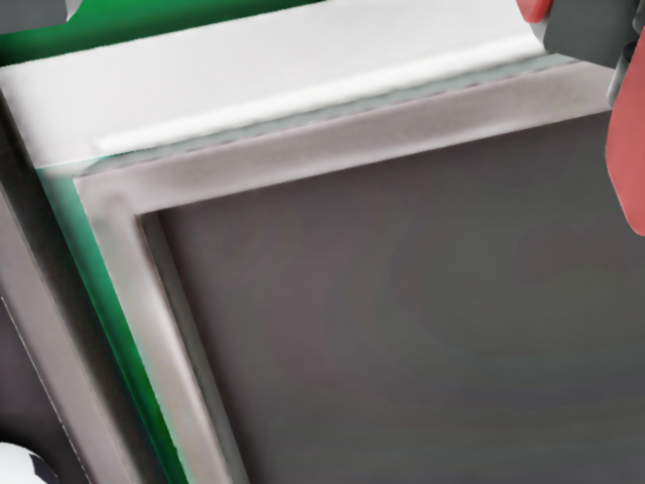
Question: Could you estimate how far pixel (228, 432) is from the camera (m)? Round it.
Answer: Somewhere near 0.28 metres.

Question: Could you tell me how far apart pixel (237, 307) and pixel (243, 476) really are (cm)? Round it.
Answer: Roughly 8 centimetres in a straight line.

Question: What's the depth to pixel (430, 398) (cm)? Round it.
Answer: Roughly 27 centimetres from the viewpoint.

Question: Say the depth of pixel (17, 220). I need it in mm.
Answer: Its depth is about 234 millimetres.

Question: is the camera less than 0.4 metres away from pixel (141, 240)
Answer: Yep

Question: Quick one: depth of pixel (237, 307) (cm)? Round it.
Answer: 26 centimetres from the camera.

